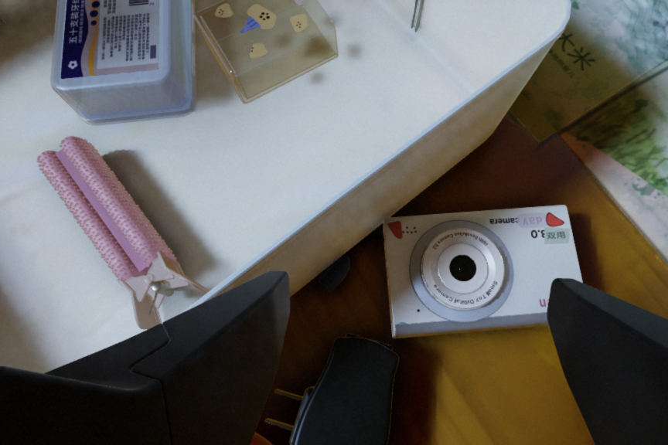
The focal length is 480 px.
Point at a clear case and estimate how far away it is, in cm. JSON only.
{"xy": [253, 40], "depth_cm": 24.9}
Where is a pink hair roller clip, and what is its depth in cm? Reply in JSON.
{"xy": [92, 195], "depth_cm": 23.0}
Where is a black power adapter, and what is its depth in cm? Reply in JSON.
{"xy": [361, 379], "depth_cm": 20.6}
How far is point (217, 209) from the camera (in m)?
0.25
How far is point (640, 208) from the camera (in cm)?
25.7
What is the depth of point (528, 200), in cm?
25.9
